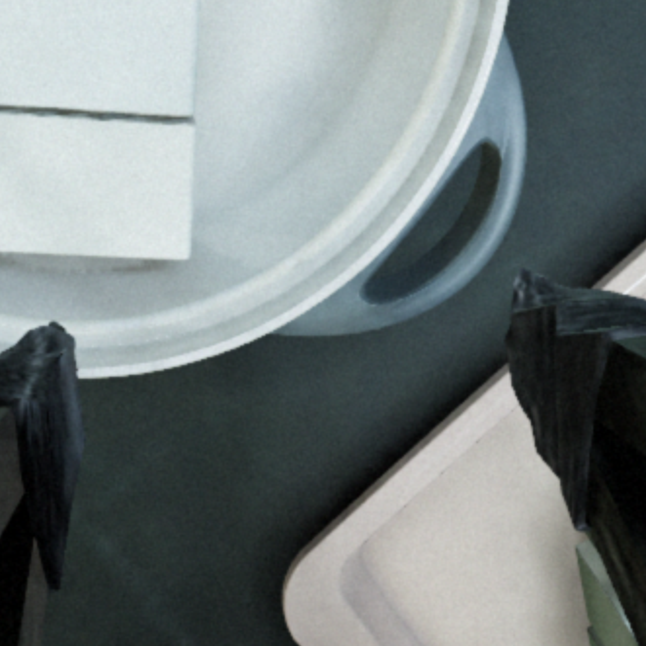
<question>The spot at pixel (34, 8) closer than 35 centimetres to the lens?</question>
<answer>yes</answer>
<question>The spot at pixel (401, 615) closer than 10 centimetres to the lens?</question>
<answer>no</answer>
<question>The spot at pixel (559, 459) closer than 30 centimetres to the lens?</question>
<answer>yes</answer>
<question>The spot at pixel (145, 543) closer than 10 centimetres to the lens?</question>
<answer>no</answer>
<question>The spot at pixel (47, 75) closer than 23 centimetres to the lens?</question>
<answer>yes</answer>
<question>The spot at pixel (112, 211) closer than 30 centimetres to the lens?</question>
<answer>yes</answer>
